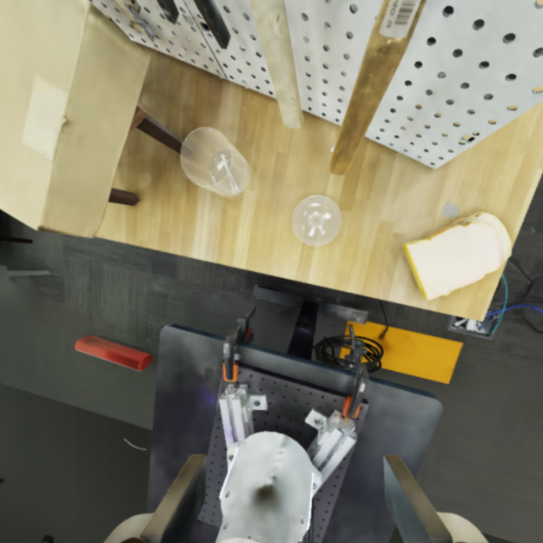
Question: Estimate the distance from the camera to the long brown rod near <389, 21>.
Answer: 12.8 cm

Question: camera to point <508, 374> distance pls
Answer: 98.3 cm

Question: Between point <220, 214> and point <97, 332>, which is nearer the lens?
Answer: point <220, 214>

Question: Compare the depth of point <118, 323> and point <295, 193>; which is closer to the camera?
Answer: point <295, 193>

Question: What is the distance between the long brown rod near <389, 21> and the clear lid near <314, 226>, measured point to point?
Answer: 26.4 cm

